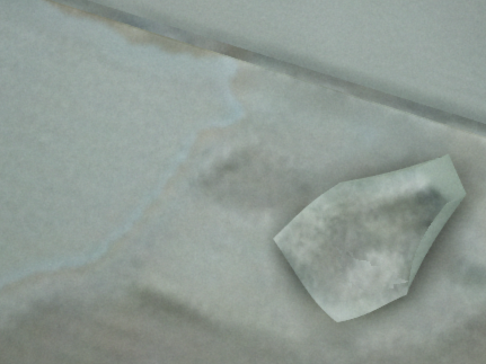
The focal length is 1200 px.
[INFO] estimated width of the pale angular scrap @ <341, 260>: 3.0 cm.
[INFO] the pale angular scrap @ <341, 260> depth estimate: 29.9 cm.
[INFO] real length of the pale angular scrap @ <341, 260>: 5.0 cm.
